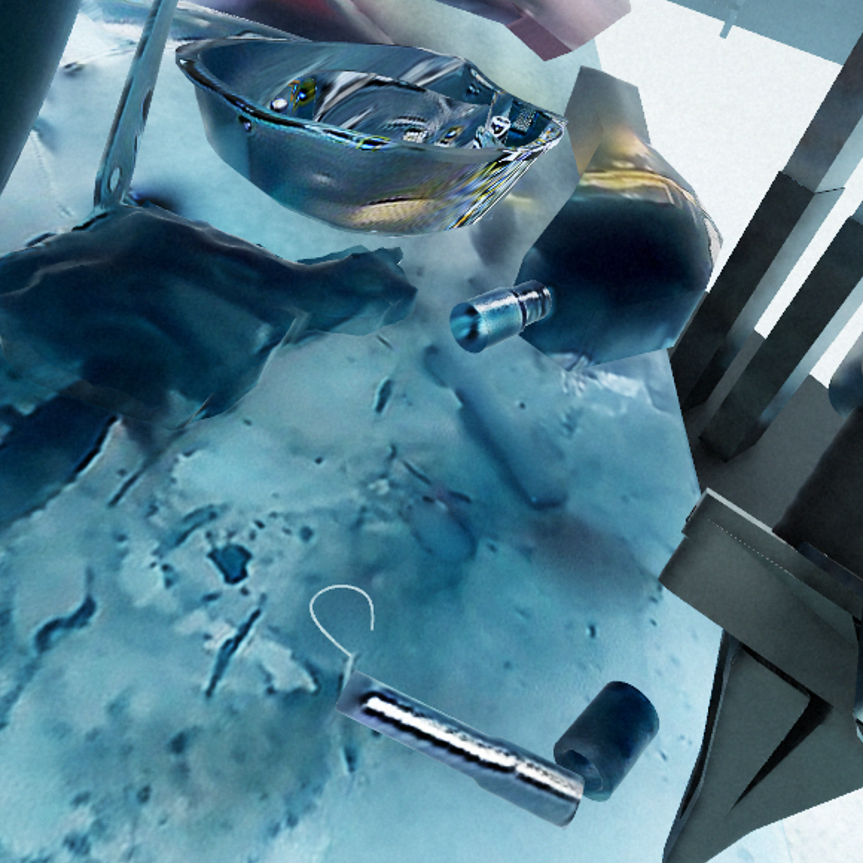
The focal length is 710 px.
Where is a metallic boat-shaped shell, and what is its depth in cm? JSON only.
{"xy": [362, 173], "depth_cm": 39.5}
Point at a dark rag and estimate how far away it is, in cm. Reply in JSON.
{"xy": [134, 313], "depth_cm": 30.5}
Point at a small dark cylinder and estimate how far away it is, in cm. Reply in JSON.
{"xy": [601, 723], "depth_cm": 23.8}
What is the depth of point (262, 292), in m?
0.342
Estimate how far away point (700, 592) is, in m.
0.188
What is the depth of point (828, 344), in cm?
87.5
